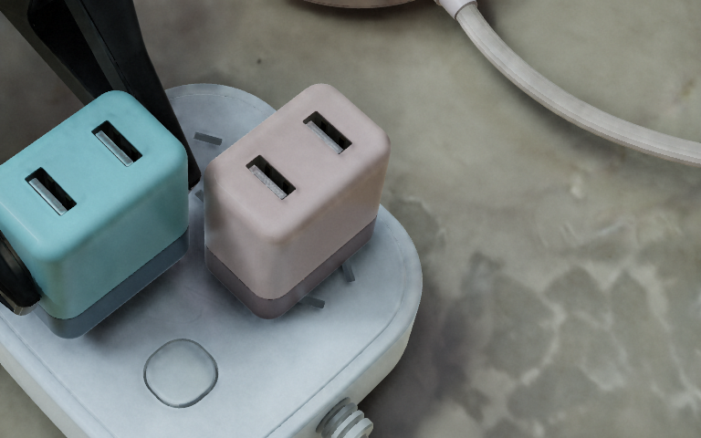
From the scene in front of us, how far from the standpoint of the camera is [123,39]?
0.980 ft

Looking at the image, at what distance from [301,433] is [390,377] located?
4.4 centimetres

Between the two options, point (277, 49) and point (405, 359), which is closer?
point (405, 359)

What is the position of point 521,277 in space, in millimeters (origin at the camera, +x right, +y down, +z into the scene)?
(49, 17, 382)

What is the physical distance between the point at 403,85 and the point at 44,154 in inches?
5.97

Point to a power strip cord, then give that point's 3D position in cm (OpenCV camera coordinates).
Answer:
[649,143], at (8.6, -2.2, 38.6)

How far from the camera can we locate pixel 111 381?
1.063 ft

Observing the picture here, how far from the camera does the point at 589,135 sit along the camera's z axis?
408 millimetres

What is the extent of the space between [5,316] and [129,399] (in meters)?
0.038

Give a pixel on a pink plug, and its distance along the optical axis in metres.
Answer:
(294, 216), 0.298 metres

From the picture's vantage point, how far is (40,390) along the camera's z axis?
0.327 m

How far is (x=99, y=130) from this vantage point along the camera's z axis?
0.965ft

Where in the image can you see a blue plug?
[130,177]

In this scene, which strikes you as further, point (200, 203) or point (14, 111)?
point (14, 111)

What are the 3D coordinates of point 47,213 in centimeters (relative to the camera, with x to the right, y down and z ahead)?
(-6.3, -0.1, 28.0)

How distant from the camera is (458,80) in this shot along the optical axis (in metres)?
0.414

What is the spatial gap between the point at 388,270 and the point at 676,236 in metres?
0.099

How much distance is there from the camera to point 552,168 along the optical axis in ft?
1.317

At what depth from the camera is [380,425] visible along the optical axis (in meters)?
0.357

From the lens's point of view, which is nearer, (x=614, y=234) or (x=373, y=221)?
(x=373, y=221)
